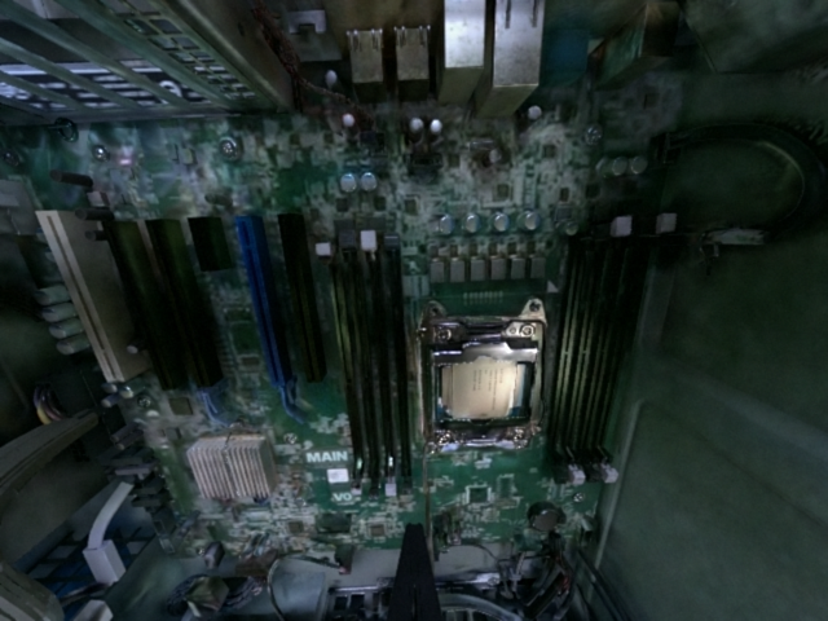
Side of point (612, 576) with respect to the end effector: left or right? right
Determine the vertical component, in the gripper camera image, of the silver cpu at (468, 400)'s offset from the gripper's pointing line. (Unit: cm) 1.8 up
How far does the arm still need to advance before the fingertips are even with the silver cpu at (468, 400)? (Unit: cm) Number only. 6.4
In the gripper frame, how far must I translate up or down so I'm aligned with point (102, 549)? (Unit: cm) 6.2 down
Does the silver cpu at (468, 400) lie left or right of the jaws? right
Determine the left-right offset of point (505, 145) from the fingertips. (Unit: cm) 4.3 right
Where's point (102, 549) relative to the claw, left or right? left
Need the vertical delta between the gripper's pointing axis and point (505, 145) in gripper coordinates. (Unit: cm) 15.3 up
